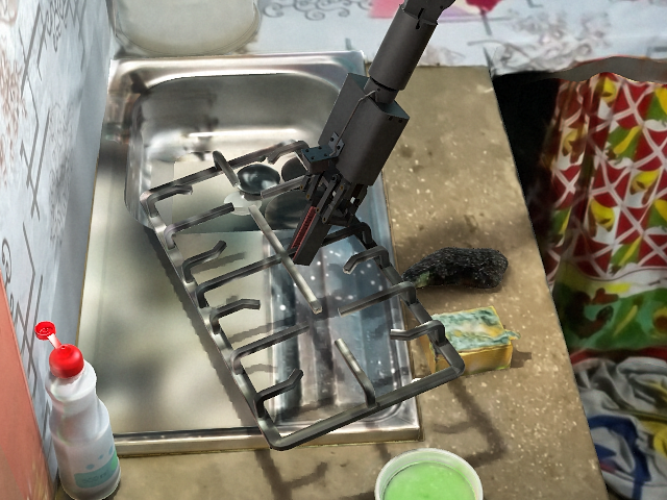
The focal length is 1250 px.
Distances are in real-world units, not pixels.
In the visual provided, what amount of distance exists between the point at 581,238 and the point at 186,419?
1.151 meters

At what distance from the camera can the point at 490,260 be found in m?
1.666

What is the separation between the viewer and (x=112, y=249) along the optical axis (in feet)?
5.558

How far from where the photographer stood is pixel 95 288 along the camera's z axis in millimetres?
1630

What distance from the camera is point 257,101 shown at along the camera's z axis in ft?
6.653

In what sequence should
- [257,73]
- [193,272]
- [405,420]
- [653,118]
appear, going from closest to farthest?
[405,420] → [193,272] → [257,73] → [653,118]

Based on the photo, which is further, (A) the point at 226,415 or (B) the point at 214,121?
(B) the point at 214,121

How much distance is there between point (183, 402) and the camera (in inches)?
58.91

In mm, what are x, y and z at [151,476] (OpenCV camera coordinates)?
(-209, 261, 1435)

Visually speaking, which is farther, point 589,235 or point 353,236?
point 589,235

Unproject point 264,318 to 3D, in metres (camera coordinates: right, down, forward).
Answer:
(-0.089, 0.088, 1.600)

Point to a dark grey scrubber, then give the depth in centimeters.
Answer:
[423,274], 164.7 centimeters

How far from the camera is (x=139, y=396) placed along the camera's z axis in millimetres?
1504

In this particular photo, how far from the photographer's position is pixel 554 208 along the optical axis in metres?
2.281

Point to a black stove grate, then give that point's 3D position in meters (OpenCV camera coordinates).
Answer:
(404,288), at (0.083, 0.044, 1.442)

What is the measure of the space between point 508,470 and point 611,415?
116.6 cm

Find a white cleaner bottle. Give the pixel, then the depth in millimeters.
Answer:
[98, 472], 1375 millimeters

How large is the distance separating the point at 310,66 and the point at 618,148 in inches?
23.78

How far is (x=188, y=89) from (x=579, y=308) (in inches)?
37.91

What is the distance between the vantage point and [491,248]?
1698 millimetres
